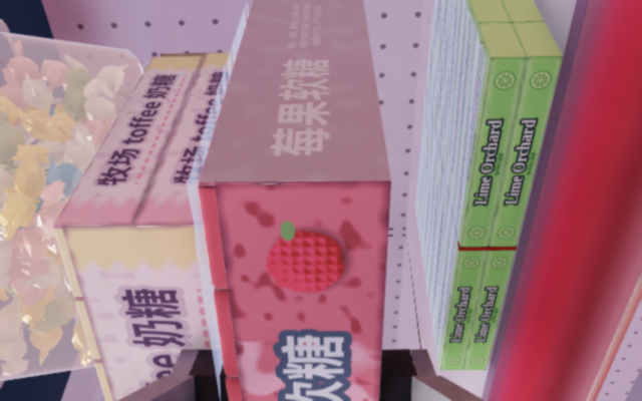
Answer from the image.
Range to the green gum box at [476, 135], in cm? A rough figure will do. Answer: Its depth is about 20 cm.
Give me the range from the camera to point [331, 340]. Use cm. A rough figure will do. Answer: It's 15 cm away.
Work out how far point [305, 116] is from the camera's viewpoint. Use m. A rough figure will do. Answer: Point [305, 116] sits about 0.15 m away.
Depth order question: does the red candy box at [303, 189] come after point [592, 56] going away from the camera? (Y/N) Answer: N
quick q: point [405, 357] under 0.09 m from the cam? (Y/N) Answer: N
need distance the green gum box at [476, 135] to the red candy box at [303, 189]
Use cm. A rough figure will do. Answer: Looks like 9 cm.
